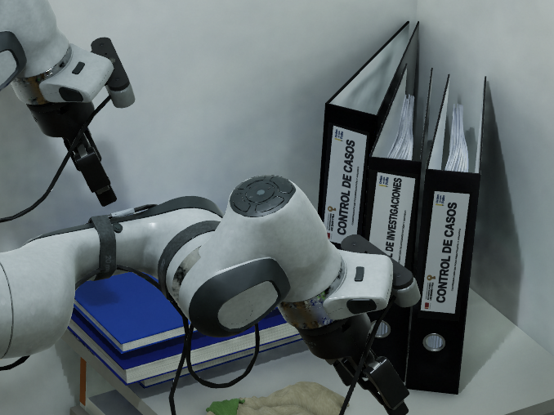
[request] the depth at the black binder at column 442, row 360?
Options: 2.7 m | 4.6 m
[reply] 4.6 m
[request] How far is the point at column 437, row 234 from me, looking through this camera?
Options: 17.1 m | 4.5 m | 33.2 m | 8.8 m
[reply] 4.5 m
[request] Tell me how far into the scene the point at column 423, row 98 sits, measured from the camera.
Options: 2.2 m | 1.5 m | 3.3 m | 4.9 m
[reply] 4.9 m
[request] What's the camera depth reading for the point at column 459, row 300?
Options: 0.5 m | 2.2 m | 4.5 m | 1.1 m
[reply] 4.5 m
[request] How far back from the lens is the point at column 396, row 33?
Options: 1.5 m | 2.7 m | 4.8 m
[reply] 4.8 m
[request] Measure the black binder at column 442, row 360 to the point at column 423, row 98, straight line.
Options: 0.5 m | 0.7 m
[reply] 0.5 m
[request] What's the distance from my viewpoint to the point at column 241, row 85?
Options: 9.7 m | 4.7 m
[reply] 4.7 m
